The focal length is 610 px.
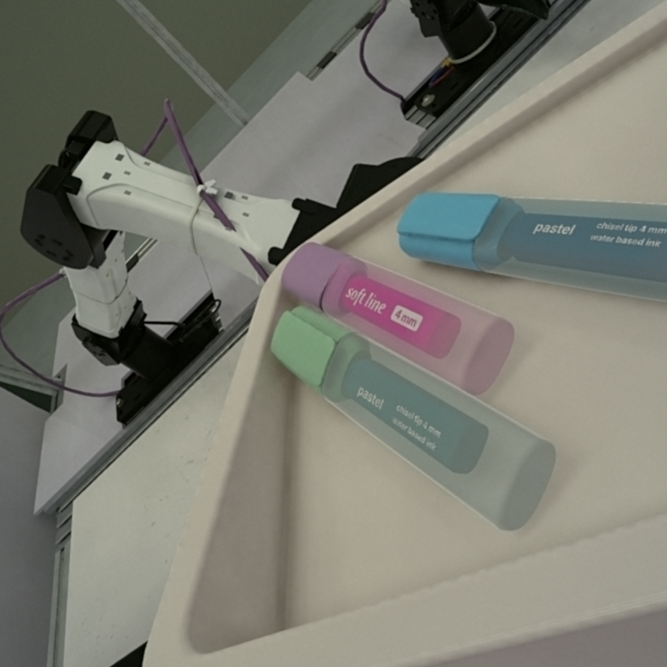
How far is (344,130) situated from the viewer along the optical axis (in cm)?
95.0

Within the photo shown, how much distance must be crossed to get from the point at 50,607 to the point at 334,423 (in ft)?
2.547

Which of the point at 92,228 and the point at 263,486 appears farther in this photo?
the point at 92,228

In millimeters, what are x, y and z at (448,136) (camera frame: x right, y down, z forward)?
(147, -251, 770)

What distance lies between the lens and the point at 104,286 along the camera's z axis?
66.0 cm

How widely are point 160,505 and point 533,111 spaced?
0.619 m

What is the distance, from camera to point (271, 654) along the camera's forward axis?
0.124 meters

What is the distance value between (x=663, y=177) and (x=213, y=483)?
0.161 metres

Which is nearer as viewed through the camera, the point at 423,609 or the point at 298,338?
the point at 423,609

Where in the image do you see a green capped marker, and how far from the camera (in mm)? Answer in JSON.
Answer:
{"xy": [520, 465], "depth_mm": 133}

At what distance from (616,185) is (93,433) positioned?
888 millimetres

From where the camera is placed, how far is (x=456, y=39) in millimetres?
759

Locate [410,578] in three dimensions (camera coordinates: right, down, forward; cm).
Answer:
(2.0, 6.3, 15.4)

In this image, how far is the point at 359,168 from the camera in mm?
416

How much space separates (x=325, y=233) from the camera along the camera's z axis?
0.270 m

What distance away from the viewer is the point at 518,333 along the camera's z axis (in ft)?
0.577

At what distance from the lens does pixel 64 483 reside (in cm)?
89.2
